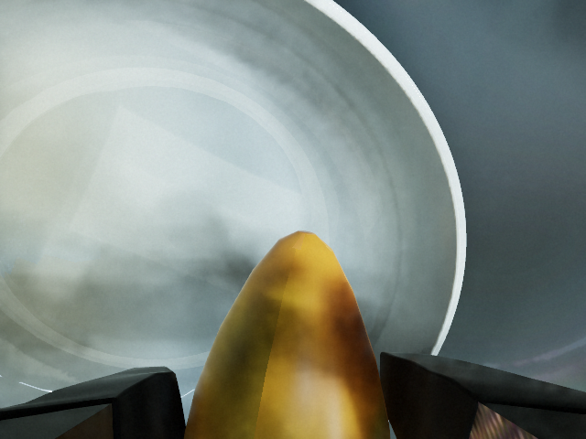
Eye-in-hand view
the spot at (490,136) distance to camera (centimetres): 10.5
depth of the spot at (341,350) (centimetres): 6.6
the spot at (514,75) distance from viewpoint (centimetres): 9.9
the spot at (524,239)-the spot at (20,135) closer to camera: spot at (20,135)
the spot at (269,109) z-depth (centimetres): 8.8
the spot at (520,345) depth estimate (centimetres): 14.2
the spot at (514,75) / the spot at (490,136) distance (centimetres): 1.5
